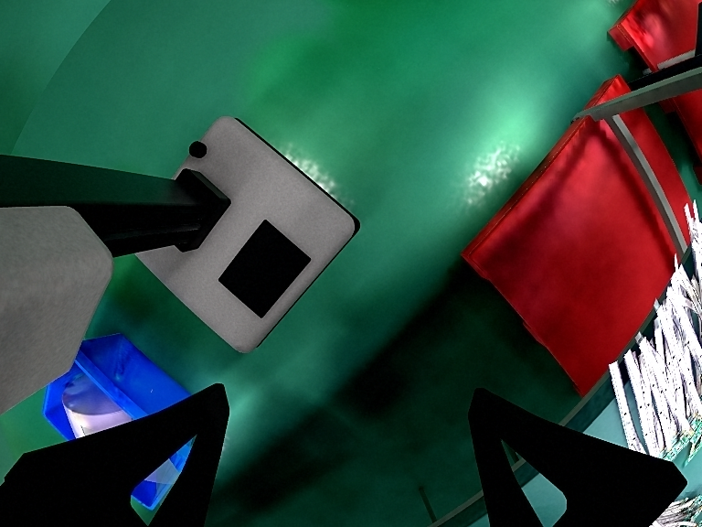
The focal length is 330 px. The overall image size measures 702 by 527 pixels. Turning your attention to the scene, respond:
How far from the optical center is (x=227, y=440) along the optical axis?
1.086 metres

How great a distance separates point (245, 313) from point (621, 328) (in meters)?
1.284

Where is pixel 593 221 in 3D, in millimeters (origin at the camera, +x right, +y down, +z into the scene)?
(791, -136, 873)

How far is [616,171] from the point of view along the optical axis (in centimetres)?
84.8

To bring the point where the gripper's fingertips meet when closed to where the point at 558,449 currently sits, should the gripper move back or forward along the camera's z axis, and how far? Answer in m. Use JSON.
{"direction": "back", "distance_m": 0.053}

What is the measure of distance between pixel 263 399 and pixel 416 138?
99.0 centimetres

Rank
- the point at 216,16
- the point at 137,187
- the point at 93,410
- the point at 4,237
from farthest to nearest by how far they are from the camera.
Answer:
the point at 216,16
the point at 93,410
the point at 137,187
the point at 4,237

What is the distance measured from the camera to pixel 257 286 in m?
0.790

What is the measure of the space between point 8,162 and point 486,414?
461mm

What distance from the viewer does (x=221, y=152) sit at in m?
0.749

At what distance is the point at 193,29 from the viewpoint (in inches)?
34.18

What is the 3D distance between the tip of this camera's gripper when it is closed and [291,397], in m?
1.050

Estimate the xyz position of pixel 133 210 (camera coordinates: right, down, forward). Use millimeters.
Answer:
(-318, -77, 409)

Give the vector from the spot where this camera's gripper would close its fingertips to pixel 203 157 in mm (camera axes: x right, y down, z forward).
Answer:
(-372, -316, 641)

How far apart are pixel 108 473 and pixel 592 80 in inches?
58.70

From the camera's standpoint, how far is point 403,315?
39.92 inches

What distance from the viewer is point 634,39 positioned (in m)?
0.764

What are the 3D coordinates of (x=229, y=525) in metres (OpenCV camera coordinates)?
(-0.583, 1.261, 1.169)

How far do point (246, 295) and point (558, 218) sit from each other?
3.030 feet

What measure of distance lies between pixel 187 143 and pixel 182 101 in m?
0.156

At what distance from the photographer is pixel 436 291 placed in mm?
1004

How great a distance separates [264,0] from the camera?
85.8 cm

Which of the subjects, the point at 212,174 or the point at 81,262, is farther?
the point at 212,174

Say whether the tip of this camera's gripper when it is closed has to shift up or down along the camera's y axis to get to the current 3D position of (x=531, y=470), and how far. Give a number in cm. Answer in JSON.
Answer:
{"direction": "down", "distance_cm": 14.4}

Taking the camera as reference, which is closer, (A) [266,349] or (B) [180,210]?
(B) [180,210]

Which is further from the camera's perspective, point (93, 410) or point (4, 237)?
point (93, 410)

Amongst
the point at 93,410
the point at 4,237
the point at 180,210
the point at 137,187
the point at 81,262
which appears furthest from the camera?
the point at 93,410
